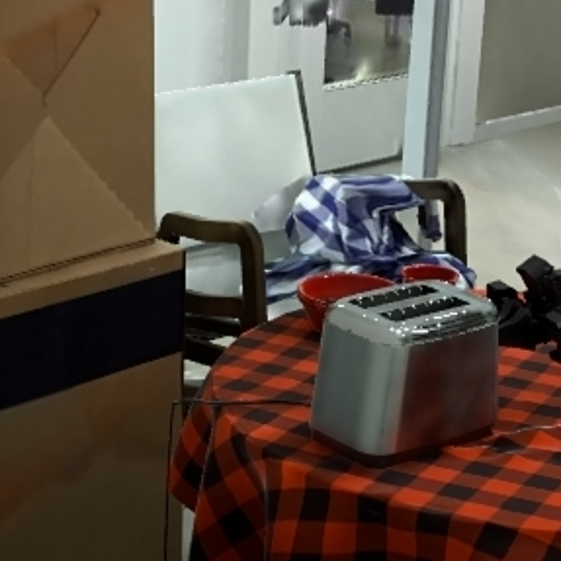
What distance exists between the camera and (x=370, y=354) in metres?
2.216

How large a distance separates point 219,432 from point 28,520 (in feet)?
2.171

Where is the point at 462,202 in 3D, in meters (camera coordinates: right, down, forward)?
(0.347, -0.149, 3.410)

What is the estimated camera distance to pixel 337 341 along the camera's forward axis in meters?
2.262

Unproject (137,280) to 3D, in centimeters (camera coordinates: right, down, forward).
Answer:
(-23.8, 0.0, 299.2)

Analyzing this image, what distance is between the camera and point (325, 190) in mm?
3567

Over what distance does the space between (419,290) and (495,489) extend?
310 millimetres

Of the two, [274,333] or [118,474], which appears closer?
[274,333]

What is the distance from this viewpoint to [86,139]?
2.903 metres

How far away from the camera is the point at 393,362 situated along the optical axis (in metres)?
2.206

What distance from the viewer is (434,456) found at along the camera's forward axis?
2.292 m

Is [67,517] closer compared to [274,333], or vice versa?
[274,333]

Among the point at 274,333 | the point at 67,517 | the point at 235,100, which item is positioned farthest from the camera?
the point at 235,100

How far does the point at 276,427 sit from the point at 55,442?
0.680m

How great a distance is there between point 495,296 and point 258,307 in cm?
71.0

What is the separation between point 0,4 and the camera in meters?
2.704

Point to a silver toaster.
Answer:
(388, 350)

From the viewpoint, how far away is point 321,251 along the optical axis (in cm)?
342.2
